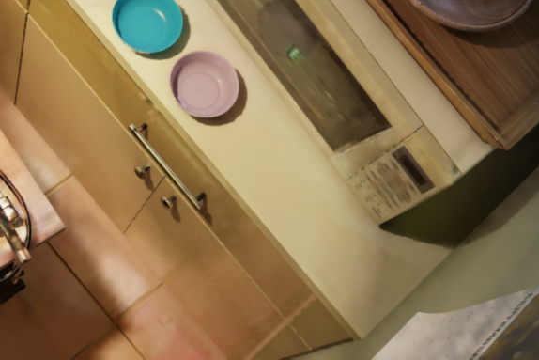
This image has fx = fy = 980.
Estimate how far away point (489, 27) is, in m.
1.403
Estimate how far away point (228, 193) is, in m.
1.645
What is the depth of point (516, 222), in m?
1.505
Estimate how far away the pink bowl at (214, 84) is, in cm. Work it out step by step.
Actual size ~ 11.7 cm
Edges: (169, 83), (239, 83)
Size in pixels = 239 - 169 = 70 px
Distance = focal length * actual size / size in pixels = 980 * 11.7 / 70 = 163.8 cm
